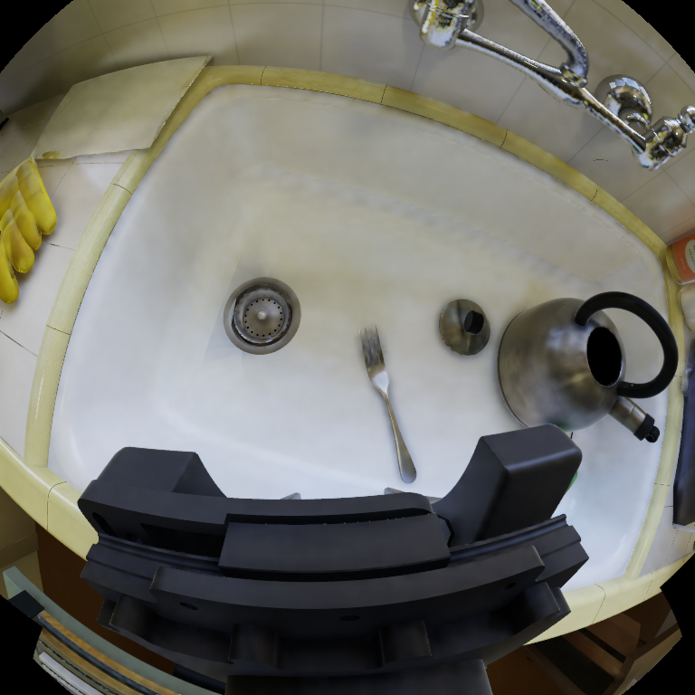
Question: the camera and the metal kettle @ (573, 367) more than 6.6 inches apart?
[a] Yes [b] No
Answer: a

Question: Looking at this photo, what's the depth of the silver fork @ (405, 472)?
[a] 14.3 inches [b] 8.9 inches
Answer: a

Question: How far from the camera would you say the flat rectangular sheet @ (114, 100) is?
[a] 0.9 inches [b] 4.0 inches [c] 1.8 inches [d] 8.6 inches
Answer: d

